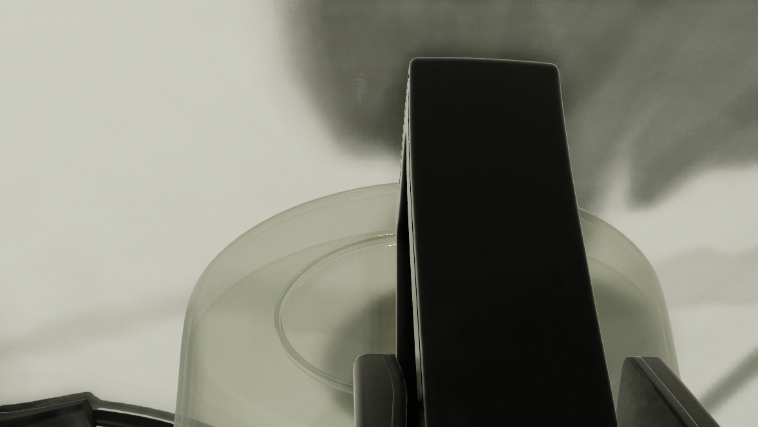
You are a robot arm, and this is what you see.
Input: pointing line of jaws within 4cm of pixel [250, 42]
Output: nope
Input: Relative move from jaws to pixel [737, 231]?
Output: 6.7cm right / 1.1cm up / 7.0cm forward
Input: Tell me the sideways distance I'd have to cover to line up with pixel [142, 373].
Output: 8.7cm left
Input: How far forward along the tool axis does pixel [250, 42] sit relative to the gripper's fingertips?
Output: 3.9cm
Input: How far is it, along the gripper's heading, from the fingertips to pixel [142, 373]?
Output: 11.0cm
